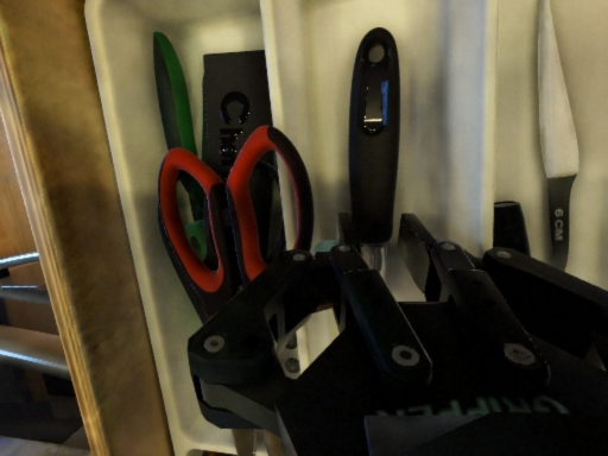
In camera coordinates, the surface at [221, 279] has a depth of 16.5 cm.
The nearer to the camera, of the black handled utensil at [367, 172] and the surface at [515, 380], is the surface at [515, 380].
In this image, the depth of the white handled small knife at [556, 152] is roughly 15.5 cm.
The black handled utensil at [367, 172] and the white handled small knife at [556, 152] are 9.4 cm apart.
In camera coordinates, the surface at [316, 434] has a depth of 6.2 cm.
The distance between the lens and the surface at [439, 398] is 6.7 cm.
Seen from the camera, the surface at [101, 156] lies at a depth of 16.8 cm.
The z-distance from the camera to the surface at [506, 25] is 15.6 cm.
